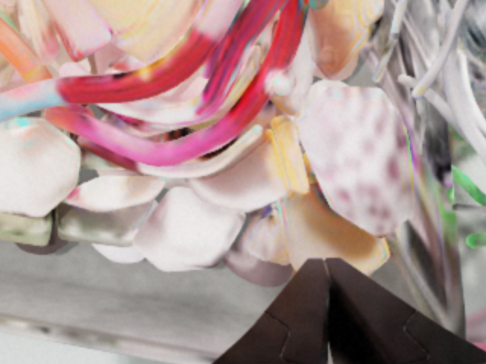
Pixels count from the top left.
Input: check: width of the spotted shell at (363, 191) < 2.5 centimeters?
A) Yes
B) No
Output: B
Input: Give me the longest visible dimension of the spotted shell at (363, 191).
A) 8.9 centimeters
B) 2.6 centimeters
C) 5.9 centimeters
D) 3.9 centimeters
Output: C
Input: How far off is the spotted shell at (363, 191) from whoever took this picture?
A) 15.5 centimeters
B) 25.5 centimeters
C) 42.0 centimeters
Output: A
